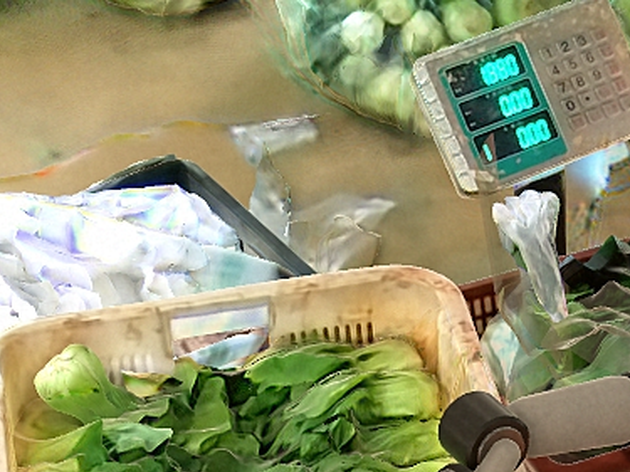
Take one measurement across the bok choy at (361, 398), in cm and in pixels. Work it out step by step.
Real span ~ 13.5 cm
Endpoints: (301, 401), (439, 395)
Span in pixels = sqrt((439 - 301)**2 + (401 - 395)**2) = 138 px
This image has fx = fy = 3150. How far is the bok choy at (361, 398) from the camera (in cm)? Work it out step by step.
Distance = focal length * real span / span in pixels = 3150 * 13.5 / 138 = 308.2 cm
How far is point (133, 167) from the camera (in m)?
3.493
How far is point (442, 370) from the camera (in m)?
3.087
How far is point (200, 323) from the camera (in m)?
3.085
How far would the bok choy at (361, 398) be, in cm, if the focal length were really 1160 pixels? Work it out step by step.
Distance = focal length * real span / span in pixels = 1160 * 13.5 / 138 = 113.5 cm
